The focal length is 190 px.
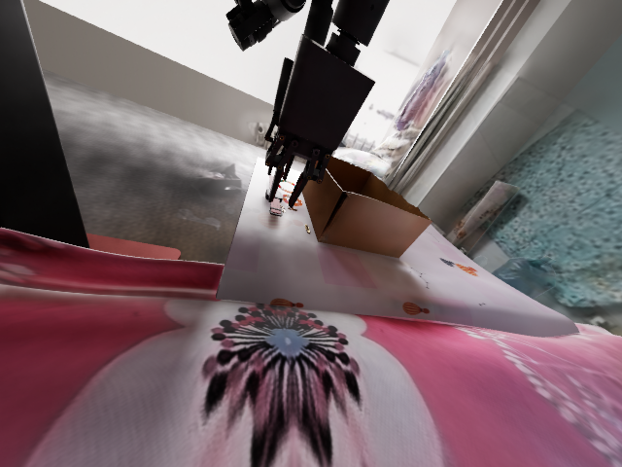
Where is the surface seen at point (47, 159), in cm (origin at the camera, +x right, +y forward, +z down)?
(-47.4, 34.2, -13.4)

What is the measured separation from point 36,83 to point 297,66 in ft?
1.42

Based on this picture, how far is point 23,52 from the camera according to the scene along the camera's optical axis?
0.913 feet

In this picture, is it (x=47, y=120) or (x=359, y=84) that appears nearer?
(x=359, y=84)

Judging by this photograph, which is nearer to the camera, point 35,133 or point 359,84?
point 359,84

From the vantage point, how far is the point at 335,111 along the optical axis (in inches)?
9.73

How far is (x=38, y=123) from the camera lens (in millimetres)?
316

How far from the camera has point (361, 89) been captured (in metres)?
0.23

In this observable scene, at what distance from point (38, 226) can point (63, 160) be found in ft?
0.44

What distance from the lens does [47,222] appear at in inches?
14.49

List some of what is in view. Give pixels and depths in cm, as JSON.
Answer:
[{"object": "brown cardboard box", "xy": [378, 217], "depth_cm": 37.5}]

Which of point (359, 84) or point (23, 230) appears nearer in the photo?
point (359, 84)

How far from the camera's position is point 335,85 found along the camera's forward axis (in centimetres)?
22.6

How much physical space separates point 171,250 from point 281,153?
2.093 feet

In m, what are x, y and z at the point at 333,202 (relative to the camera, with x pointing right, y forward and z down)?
(0.042, 0.347, -0.056)

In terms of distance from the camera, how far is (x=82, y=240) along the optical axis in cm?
45.9

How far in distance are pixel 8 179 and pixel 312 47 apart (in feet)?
1.62

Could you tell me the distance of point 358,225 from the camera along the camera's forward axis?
37.6cm
